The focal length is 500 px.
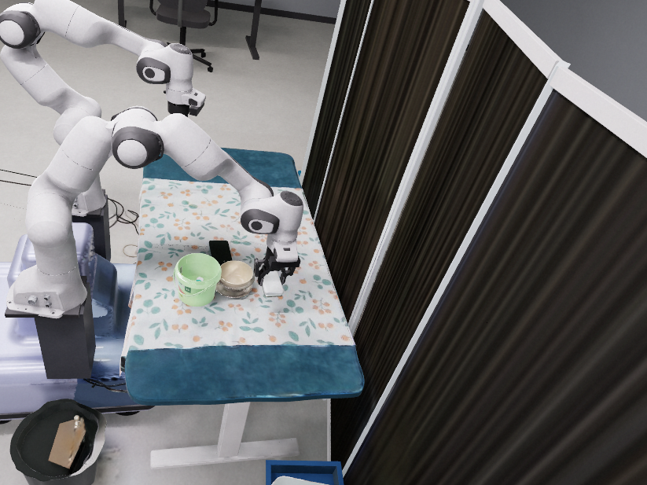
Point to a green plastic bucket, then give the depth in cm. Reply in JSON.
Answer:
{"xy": [185, 284], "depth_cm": 154.0}

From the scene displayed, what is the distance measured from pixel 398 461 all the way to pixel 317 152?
6.909 feet

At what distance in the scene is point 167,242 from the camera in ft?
5.979

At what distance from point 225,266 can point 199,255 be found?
113 millimetres

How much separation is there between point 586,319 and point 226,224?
143.6cm

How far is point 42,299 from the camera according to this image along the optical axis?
142.7 cm

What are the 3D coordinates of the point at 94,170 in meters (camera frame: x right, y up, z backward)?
(-0.581, 0.181, -1.240)

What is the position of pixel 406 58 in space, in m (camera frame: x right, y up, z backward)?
(0.245, 0.555, -1.556)

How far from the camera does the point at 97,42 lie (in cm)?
154.5

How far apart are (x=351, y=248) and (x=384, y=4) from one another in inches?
33.64

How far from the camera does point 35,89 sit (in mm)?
1548

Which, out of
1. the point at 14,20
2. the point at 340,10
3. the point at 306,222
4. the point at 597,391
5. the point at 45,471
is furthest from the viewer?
the point at 340,10

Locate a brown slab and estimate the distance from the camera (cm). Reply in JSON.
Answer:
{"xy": [67, 446], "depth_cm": 161.1}

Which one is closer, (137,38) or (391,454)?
(391,454)

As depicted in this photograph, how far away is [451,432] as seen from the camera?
1134 mm

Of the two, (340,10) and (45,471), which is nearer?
(45,471)

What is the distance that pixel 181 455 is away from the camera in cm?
192.7

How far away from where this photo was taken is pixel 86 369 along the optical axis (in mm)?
1653

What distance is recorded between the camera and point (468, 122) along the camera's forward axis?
124.8 cm
